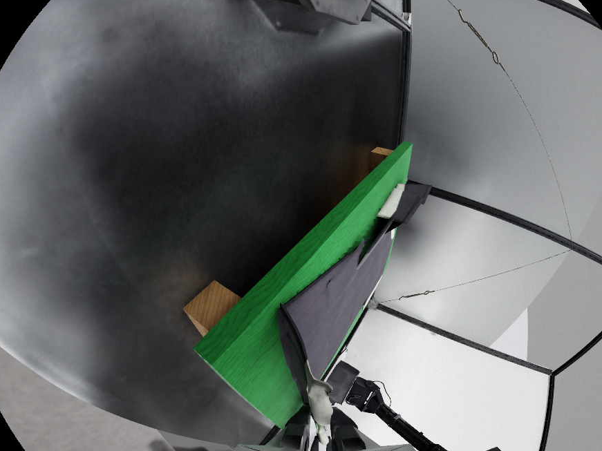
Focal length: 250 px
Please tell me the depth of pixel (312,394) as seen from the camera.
11.8 cm from the camera.

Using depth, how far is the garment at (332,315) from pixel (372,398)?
Roughly 49.2 cm.

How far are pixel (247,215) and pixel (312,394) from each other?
approx 16.2 cm

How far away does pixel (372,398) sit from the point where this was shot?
About 56.6 cm from the camera.

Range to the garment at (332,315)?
Roughly 30.2 cm from the viewpoint.

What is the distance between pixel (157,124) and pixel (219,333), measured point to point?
13.9 cm or so.

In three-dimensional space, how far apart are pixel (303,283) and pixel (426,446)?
That's roughly 64.0 cm.

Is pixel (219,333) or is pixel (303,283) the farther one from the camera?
Pixel (303,283), by depth.

